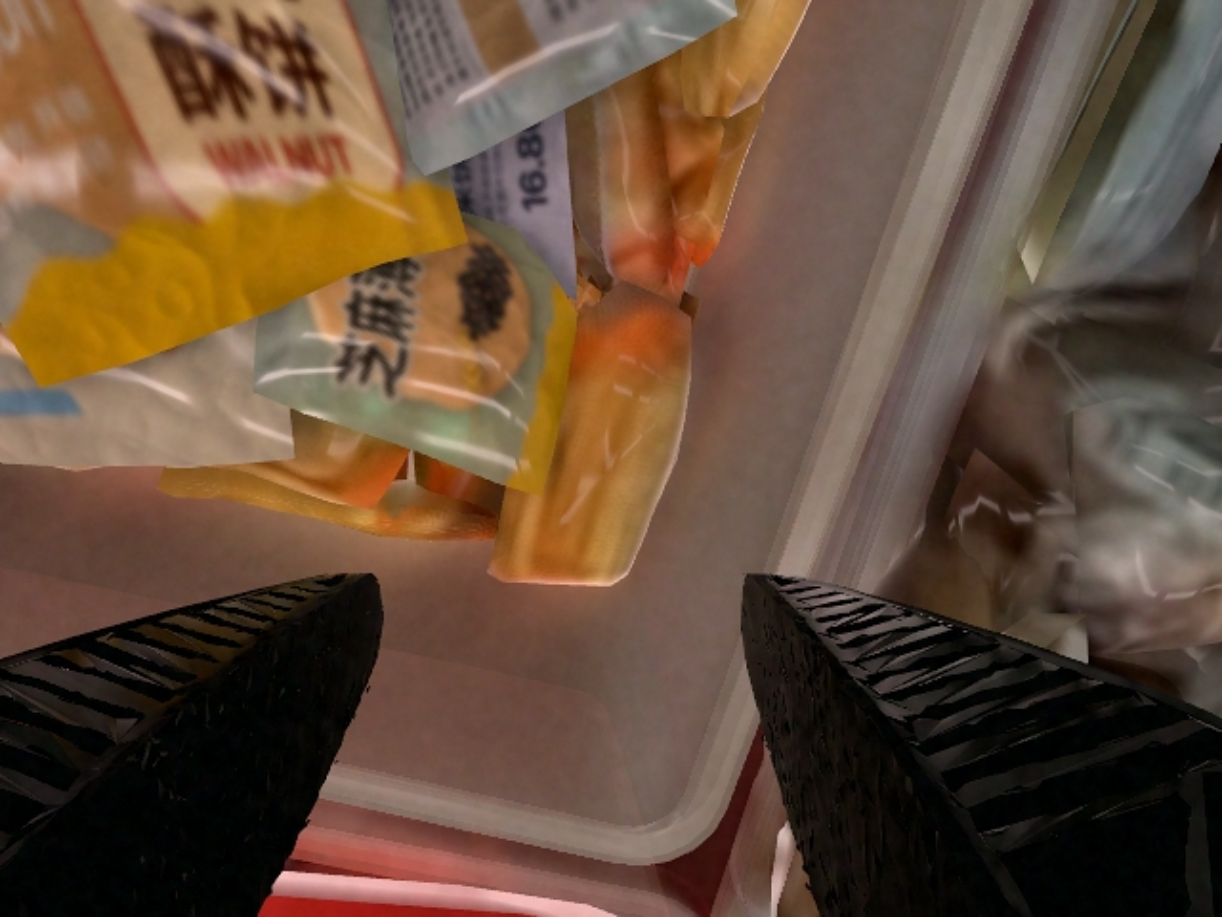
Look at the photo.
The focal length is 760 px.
**Report the depth value at the orange snack packet at [577, 524]. Round it.**
about 24 cm

**For a two-finger grasp, how wide is the sesame biscuit pack at [432, 331]? Round it.**
about 7 cm

**Give the depth of the sesame biscuit pack at [432, 331] relative to the camera. Round it.**
about 21 cm

